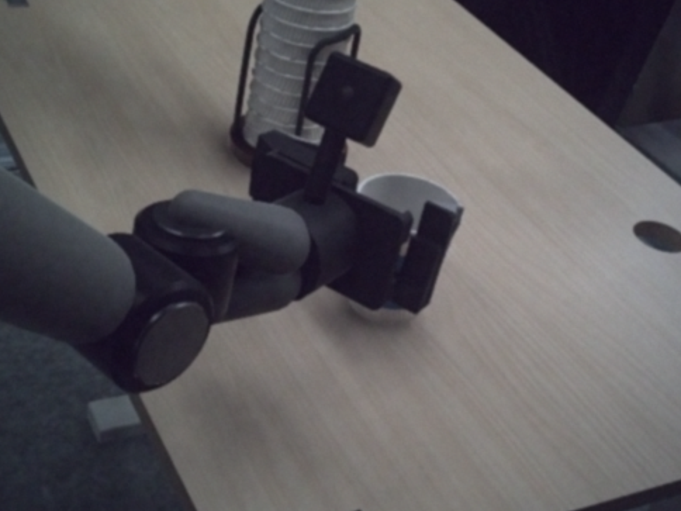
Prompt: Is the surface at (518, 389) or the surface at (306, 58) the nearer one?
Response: The surface at (518, 389) is in front.

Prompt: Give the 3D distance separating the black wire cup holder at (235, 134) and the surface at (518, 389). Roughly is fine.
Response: They're about 14 in apart.

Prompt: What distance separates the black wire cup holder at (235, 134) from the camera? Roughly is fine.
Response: 40 in or so.

